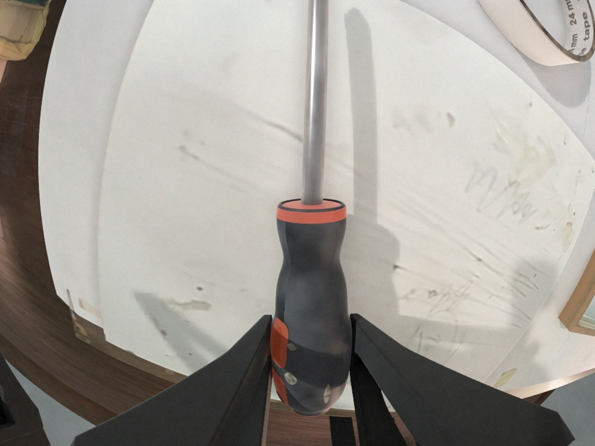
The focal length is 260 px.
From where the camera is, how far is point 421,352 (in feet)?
0.383

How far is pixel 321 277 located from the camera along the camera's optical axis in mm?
68

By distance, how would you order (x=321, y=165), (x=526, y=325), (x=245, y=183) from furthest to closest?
(x=526, y=325) → (x=245, y=183) → (x=321, y=165)

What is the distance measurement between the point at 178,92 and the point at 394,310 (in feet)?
0.407

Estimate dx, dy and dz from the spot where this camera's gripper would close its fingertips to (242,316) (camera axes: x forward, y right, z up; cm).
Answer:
(1.6, -2.9, -0.2)

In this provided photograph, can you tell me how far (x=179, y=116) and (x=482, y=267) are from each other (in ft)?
0.467

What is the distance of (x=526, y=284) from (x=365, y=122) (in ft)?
0.421

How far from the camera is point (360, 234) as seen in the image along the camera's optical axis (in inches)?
3.74

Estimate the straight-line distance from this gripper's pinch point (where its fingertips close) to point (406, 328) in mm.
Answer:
52

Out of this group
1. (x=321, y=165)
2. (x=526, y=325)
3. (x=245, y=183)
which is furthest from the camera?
(x=526, y=325)

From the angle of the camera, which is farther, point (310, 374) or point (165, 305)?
point (165, 305)

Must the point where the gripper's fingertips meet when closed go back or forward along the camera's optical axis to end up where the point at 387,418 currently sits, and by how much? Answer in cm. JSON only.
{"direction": "back", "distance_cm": 3.0}

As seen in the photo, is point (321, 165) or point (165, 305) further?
point (165, 305)

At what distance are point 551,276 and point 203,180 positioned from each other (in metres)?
0.196

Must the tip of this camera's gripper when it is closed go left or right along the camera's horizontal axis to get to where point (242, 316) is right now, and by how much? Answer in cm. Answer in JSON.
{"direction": "left", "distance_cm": 2.9}

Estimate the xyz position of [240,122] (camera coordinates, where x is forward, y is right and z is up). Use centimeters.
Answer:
(8.2, -1.9, 3.4)

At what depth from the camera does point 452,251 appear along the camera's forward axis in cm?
9.8

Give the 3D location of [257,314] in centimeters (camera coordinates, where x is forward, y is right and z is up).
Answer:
(10.7, -1.7, -3.9)

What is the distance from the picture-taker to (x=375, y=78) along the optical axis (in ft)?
0.253

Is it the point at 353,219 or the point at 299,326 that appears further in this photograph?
the point at 353,219

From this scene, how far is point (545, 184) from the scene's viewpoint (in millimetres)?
87

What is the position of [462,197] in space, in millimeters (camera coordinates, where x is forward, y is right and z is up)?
(90, 66, 10)

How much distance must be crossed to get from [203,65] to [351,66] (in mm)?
51

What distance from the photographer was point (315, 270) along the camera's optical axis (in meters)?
0.068

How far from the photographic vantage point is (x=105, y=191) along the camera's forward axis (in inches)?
3.52

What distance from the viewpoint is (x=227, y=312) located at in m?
0.107

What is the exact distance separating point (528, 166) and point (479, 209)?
36 mm
